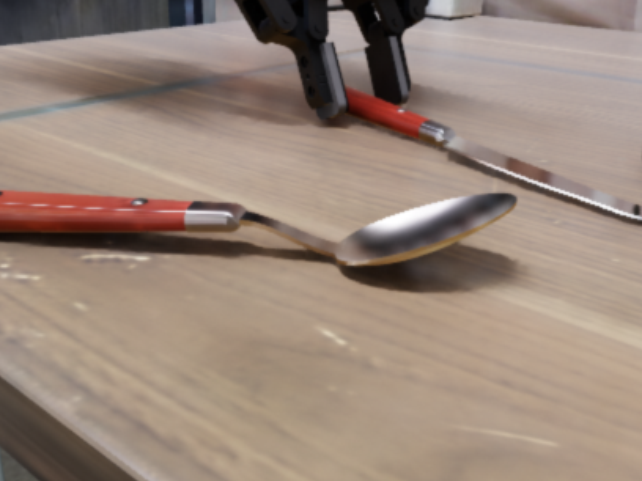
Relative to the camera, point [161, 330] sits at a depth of 19.6 centimeters.
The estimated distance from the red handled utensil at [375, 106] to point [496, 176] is 9.2 centimeters.
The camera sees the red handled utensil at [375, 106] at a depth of 37.5 centimeters.
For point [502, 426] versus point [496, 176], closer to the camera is point [502, 426].
